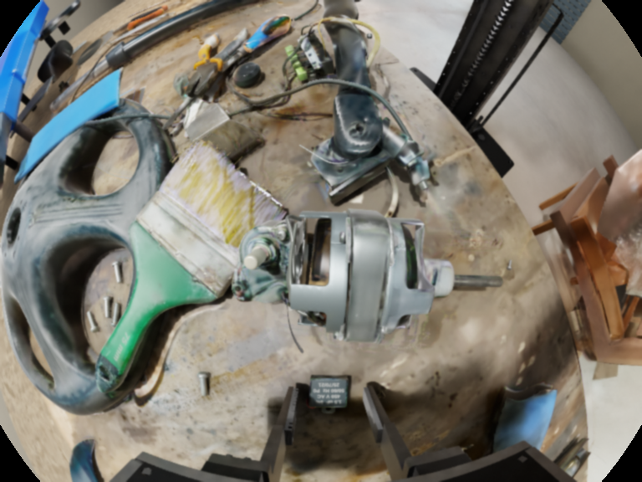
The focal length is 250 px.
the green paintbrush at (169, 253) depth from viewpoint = 17.1 cm.
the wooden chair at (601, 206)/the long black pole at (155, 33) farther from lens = The wooden chair.
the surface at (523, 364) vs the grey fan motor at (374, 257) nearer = The grey fan motor at (374, 257).
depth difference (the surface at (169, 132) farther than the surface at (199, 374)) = 6.9 cm.
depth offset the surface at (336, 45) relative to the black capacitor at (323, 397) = 4.6 cm.
